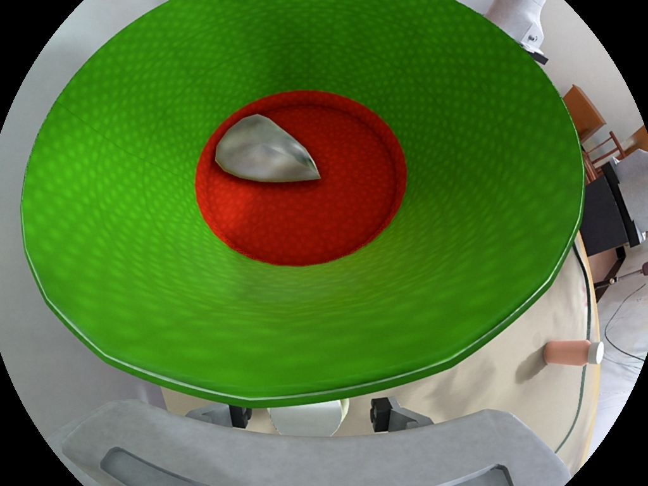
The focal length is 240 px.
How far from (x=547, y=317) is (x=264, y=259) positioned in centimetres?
38.5

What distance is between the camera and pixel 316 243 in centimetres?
23.0

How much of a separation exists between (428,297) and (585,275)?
0.470m

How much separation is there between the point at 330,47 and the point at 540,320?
44.8 cm

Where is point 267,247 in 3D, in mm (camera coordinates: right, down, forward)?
(-56, 4, 228)

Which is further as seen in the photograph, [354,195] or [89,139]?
[354,195]

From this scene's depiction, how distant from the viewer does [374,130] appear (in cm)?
27.2

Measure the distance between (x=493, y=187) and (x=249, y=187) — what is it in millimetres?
229

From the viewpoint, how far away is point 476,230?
0.322 ft

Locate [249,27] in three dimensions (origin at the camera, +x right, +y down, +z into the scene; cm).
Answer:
(-8.6, -25.0, 18.3)

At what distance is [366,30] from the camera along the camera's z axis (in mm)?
188

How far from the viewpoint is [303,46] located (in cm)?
21.7

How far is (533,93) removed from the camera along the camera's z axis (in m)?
0.086

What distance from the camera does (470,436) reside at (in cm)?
6.0

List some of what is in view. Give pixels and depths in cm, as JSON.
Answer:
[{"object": "pink bottle", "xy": [562, 355], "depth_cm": 16.4}]

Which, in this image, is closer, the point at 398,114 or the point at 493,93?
the point at 493,93

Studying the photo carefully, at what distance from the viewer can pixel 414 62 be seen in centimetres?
18.6

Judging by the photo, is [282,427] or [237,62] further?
[237,62]
